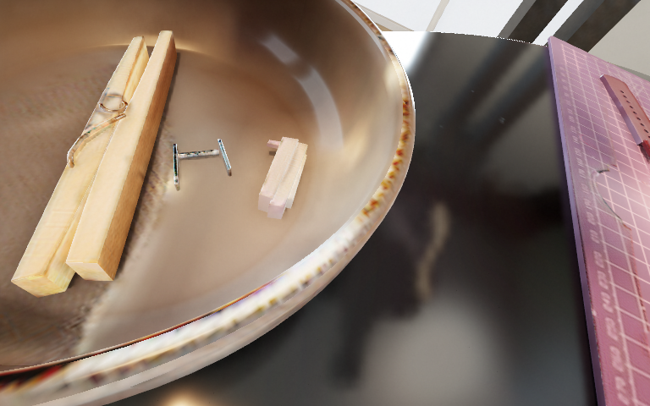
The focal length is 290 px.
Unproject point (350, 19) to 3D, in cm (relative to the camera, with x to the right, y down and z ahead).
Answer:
(0.6, -4.5, 7.2)

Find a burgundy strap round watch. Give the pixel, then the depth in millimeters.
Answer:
(620, 94), 208 millimeters

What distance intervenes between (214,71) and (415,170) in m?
0.08

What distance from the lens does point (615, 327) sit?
10.0 centimetres

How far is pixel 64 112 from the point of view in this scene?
0.235 ft

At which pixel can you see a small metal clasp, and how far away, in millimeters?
[215,151], 74 millimeters

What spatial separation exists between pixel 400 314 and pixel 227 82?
0.290 ft

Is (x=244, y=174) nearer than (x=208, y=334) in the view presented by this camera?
No

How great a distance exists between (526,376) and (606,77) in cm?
24.9

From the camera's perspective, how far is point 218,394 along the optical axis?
0.218 ft

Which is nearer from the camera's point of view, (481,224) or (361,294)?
(361,294)

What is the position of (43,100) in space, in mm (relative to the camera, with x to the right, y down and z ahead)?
(-69, -25, 72)

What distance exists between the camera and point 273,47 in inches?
3.64

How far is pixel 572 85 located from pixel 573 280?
0.17 metres

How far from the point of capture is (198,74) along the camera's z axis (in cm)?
9.0

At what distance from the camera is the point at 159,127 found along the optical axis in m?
0.08

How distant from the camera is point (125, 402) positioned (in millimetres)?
62

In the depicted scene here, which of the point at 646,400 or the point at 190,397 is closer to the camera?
the point at 190,397

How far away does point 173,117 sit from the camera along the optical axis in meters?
0.08

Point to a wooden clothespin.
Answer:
(102,214)
